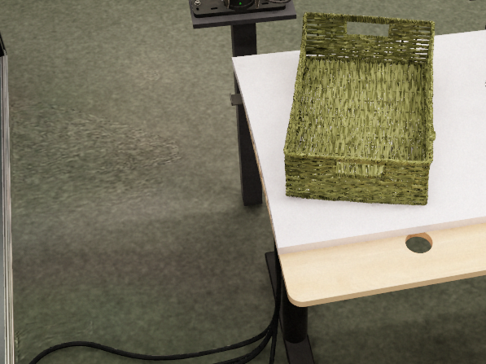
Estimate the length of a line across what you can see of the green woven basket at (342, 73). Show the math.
True size ≈ 26.1 cm
Edge pixels: (291, 104), (433, 113)
Size in pixels = √((433 − 291)² + (113 − 104)²) = 142 px
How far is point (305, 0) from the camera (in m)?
3.122
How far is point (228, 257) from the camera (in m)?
2.402
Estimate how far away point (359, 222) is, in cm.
167.0
